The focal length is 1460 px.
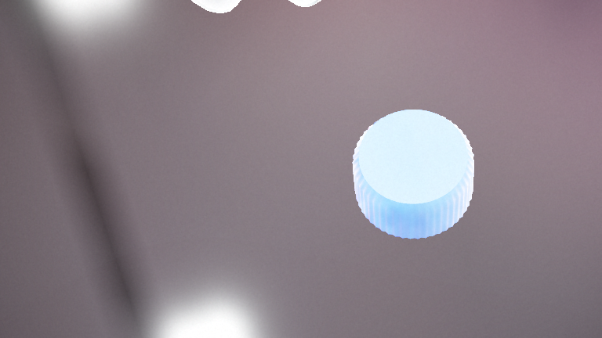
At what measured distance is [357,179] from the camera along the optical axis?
1.193ft

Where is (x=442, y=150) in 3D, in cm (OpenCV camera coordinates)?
(3.5, -0.5, 36.3)

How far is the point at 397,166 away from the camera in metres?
0.362

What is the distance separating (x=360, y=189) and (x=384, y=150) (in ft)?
0.038

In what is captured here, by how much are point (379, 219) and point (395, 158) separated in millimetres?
16

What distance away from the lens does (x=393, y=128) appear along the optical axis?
367 millimetres

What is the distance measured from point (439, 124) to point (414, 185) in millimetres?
18

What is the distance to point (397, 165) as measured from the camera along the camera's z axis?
0.362 metres

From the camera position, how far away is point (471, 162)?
0.363 m

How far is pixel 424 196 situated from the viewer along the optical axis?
357 mm

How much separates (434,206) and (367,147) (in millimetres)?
23

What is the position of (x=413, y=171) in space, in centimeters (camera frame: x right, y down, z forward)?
(2.8, 0.1, 36.1)

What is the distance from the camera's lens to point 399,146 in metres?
0.365

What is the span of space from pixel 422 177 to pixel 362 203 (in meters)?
0.019

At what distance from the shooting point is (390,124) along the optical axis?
14.49 inches

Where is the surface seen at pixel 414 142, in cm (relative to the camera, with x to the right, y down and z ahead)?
(2.8, -0.7, 36.5)

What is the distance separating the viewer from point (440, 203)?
1.174ft
